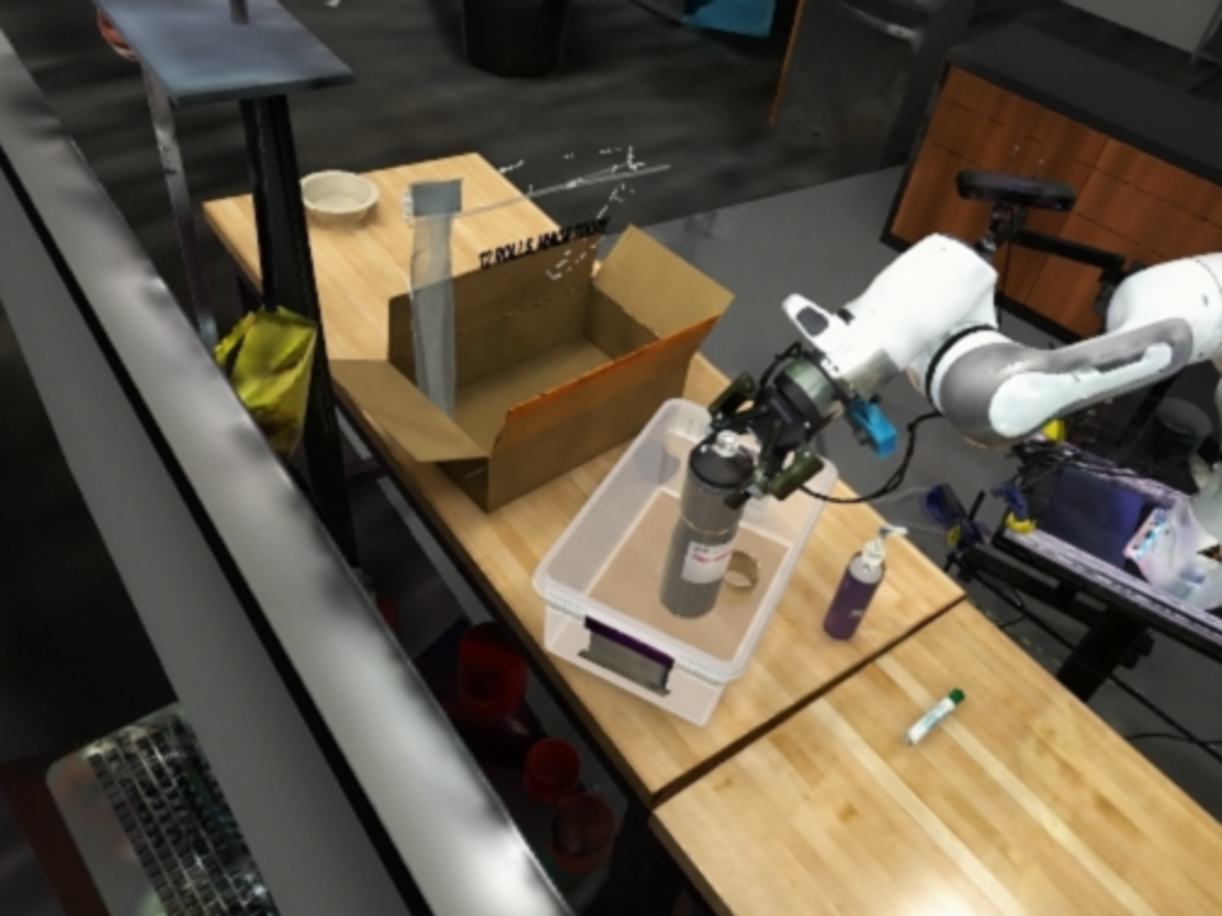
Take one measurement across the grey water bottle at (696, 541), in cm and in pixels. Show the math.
True span ≈ 6.8 cm
Opposite edges: (671, 535), (730, 549)
Span in pixels = √((730 − 671)² + (549 − 535)²) = 61 px
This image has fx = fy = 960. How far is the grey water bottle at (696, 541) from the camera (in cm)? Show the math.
Depth = focal length × true span ÷ span in pixels = 960 × 6.8 ÷ 61 = 107.0 cm
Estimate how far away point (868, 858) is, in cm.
111.0
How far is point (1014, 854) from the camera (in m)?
1.142
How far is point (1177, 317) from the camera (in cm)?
93.9
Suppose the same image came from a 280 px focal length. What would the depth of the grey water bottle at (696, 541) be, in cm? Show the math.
Depth = focal length × true span ÷ span in pixels = 280 × 6.8 ÷ 61 = 31.2 cm
